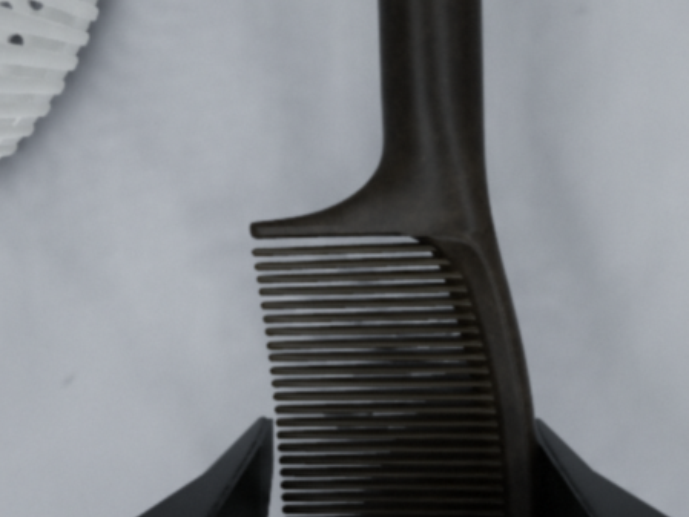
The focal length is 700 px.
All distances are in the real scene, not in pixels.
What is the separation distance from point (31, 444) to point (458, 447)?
0.436 ft

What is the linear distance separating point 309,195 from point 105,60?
0.063 meters

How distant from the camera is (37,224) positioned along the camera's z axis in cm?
19.6

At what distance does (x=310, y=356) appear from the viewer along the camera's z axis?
0.444ft

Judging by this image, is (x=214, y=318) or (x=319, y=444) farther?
(x=214, y=318)

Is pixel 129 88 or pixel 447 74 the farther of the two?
pixel 129 88

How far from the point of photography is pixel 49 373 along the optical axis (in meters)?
0.202

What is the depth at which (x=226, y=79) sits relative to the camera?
0.187m

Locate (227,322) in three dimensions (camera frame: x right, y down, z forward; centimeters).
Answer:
(-3.2, 1.8, 19.7)

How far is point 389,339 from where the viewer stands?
0.133 meters

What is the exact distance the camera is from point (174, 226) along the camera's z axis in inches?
7.63

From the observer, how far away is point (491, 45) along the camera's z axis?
0.181m

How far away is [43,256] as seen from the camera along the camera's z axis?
0.646 feet

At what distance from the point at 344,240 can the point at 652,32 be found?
9.8 centimetres

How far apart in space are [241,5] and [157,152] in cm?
4.4

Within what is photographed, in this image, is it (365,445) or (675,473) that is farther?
(675,473)

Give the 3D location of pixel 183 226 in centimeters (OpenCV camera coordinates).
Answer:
(-4.3, -0.9, 19.4)

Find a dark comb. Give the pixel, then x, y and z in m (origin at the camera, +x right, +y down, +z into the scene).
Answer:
[441, 510], at (0.019, 0.049, 0.136)
